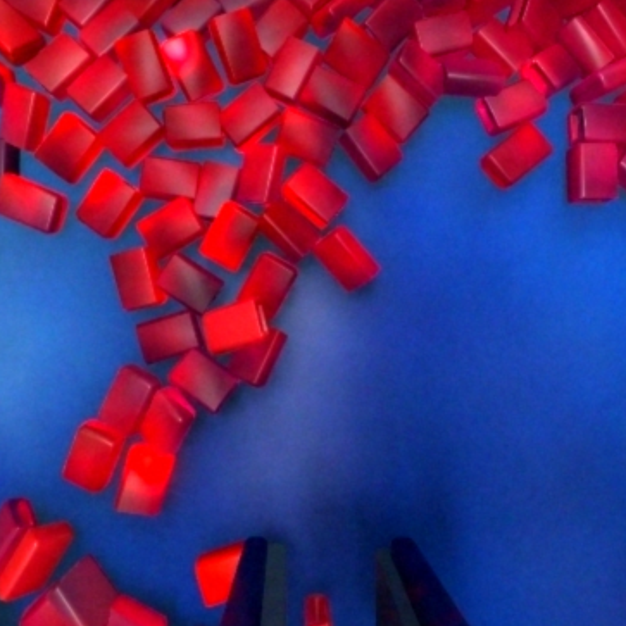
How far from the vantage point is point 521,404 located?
76mm

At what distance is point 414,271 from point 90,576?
3.26 inches

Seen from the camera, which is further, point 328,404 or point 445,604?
point 328,404

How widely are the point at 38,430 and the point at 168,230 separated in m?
0.047

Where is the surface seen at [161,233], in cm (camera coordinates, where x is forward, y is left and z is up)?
(6.7, 2.9, 1.5)

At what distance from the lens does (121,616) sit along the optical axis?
6.5 cm

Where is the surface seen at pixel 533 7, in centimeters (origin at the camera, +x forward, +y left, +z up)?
(6.9, -4.0, 5.7)

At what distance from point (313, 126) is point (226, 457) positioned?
6.5 cm

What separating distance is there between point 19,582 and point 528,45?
0.442 feet

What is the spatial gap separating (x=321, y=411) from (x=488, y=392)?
33mm

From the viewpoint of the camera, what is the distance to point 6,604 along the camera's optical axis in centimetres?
6.9

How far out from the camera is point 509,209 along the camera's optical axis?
7.7 cm

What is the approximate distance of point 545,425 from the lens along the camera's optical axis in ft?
0.252

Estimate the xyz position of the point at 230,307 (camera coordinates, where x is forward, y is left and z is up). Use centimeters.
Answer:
(6.4, 1.5, 0.1)

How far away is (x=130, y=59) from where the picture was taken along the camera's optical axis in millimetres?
65

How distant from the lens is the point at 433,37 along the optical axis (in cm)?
7.1

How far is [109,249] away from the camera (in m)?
0.071

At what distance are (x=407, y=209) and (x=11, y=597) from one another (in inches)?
3.92

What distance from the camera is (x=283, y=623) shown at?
0.153 ft

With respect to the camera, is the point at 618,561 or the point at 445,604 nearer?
the point at 445,604
